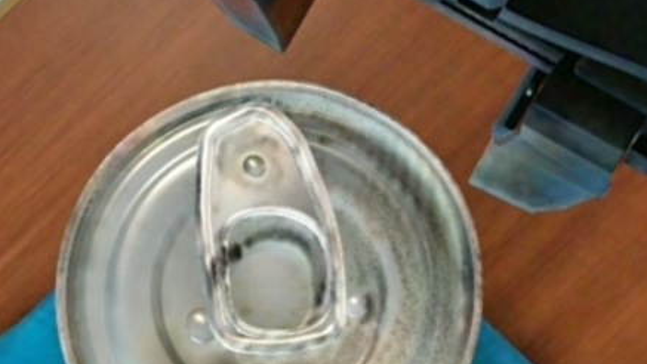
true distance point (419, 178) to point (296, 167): 20 millimeters
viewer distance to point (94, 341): 282 millimeters
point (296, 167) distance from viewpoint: 287 millimeters
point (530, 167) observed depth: 249 millimeters
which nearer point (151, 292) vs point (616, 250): point (151, 292)
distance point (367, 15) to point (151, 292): 119 millimeters
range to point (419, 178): 287 millimeters
